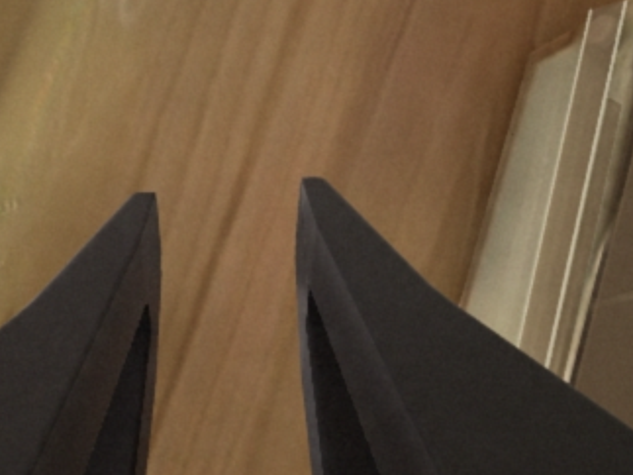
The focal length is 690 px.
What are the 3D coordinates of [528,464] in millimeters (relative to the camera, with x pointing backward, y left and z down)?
(-41, -11, 12)

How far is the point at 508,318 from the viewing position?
0.267 metres

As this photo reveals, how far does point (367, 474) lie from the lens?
7.8 centimetres

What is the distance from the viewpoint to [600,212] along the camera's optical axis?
24.4cm

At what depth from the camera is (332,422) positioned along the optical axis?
80 mm

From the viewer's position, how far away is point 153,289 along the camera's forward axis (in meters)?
0.089

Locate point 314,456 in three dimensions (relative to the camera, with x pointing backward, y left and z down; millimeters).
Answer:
(-84, 1, 25)

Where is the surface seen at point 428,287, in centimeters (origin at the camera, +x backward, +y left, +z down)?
(-6.0, -0.9, 0.4)

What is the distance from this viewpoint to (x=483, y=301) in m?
0.282

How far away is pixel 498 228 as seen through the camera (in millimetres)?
289

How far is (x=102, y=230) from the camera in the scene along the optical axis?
7.5 centimetres

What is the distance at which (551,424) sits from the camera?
4.4 cm

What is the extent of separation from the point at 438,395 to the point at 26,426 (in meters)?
0.026
